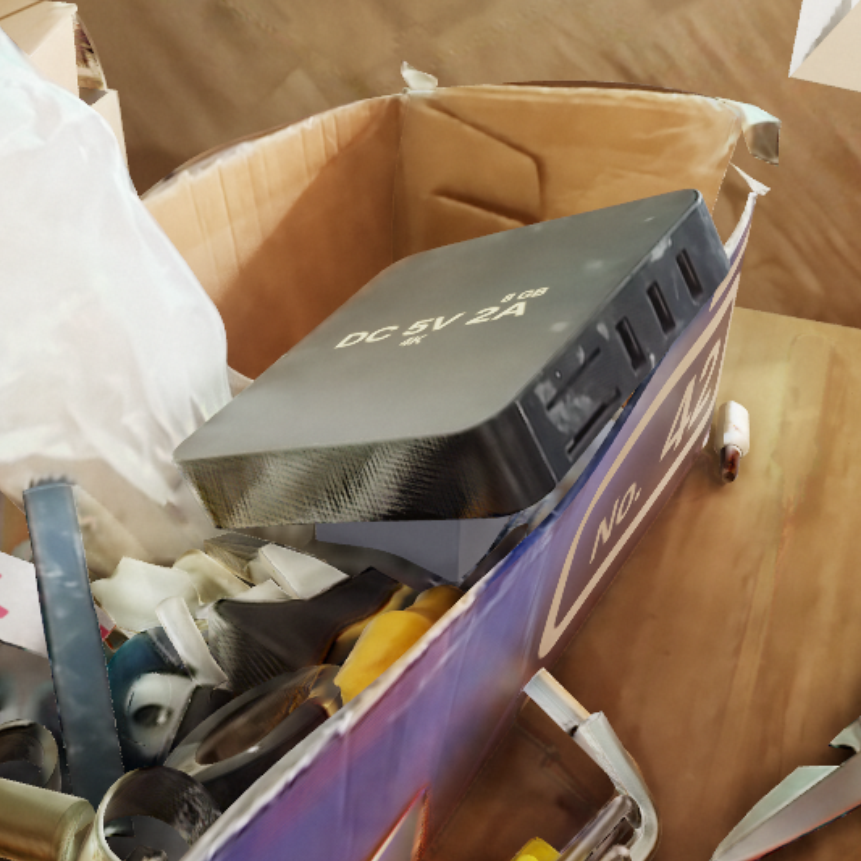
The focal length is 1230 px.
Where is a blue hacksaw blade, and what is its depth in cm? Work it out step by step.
Pixel: (58, 559)
Edge pixels: (47, 653), (103, 643)
Size in the image = sqrt((103 - 47)^2 + (653 - 643)^2) = 57 px
Actual size ≈ 1.3 cm
Depth = focal length * actual size / size in the image = 1230 * 1.3 / 57 = 28.1 cm
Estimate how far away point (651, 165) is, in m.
0.443
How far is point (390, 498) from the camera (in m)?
0.277
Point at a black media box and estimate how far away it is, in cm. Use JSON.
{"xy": [390, 417], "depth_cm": 27.6}
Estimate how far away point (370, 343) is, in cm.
33.2
